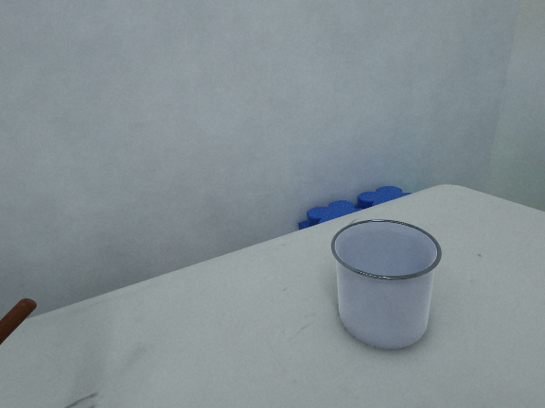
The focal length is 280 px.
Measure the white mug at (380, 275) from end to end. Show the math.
Actual size ≈ 13.9 cm
Endpoints: (366, 342), (392, 220)
Apparent size = √((392 - 366)² + (342 - 220)²) = 125 px
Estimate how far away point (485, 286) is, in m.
0.352
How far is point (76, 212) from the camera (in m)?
0.532
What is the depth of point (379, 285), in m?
0.256
